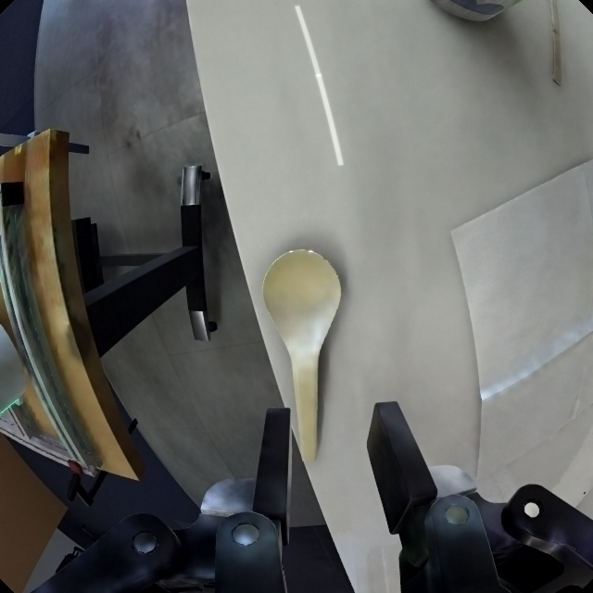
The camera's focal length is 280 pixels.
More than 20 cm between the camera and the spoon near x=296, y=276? no
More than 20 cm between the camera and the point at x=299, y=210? no
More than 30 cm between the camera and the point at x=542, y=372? no
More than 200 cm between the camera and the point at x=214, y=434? no
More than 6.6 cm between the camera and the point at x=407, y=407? yes
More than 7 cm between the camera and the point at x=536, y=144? yes
